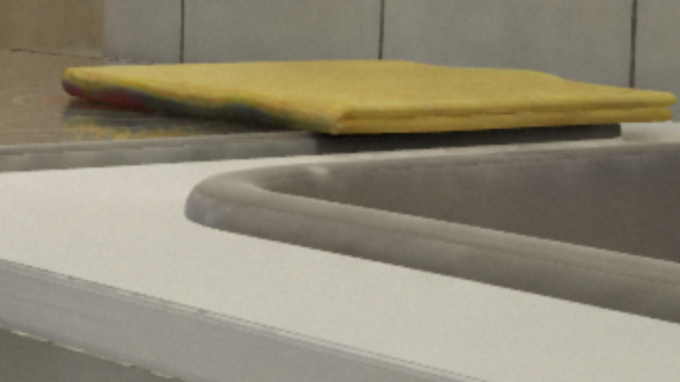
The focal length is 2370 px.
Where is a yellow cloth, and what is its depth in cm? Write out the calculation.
Pixel: (499, 99)
Edge pixels: (78, 97), (675, 97)
Span in pixels = 675 - 78 = 597 px
Real span ≈ 14.1 cm
Depth = focal length * real span / span in pixels = 2370 * 14.1 / 597 = 56.0 cm
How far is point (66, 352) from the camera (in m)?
0.350
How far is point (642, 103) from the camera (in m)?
0.556
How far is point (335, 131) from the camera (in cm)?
49.9
